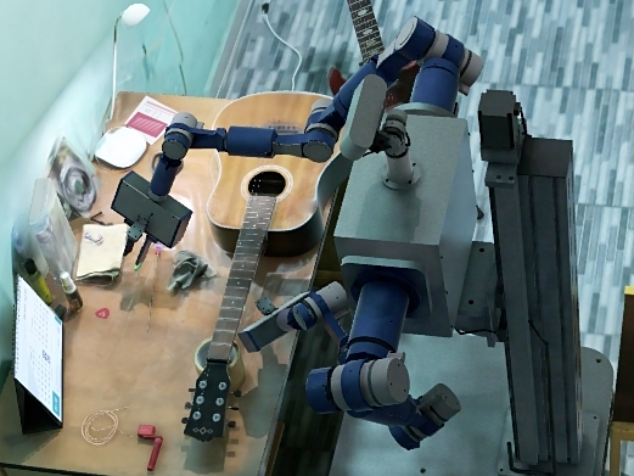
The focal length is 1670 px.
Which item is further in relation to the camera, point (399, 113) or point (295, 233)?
point (295, 233)

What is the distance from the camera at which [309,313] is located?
3.034m

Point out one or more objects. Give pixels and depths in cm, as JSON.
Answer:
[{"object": "acoustic guitar", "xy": [246, 227], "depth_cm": 344.1}, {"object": "translucent plastic storage box", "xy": [46, 207], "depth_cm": 340.0}, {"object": "desk calendar", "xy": [48, 412], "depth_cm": 327.3}]

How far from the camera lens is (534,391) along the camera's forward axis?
3192mm

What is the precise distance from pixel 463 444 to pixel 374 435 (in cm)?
18.9

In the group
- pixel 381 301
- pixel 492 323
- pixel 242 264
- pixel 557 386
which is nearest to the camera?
pixel 381 301

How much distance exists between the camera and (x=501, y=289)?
290.6cm

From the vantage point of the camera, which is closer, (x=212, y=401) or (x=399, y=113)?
(x=399, y=113)

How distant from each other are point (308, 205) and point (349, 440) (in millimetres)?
501

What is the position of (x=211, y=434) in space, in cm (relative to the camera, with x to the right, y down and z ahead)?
(-20.1, 37.2, 317.9)

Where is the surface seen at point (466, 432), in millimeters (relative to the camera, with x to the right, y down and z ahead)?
(312, 406, 3471)

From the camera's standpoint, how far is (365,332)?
269.7cm

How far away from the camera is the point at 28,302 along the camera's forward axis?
3.335 metres

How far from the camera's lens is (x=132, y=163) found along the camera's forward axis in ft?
12.204

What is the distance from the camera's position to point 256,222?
3445 millimetres

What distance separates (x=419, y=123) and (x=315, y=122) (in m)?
0.419

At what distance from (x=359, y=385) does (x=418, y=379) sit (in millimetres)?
944

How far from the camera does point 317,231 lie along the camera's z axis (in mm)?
3486
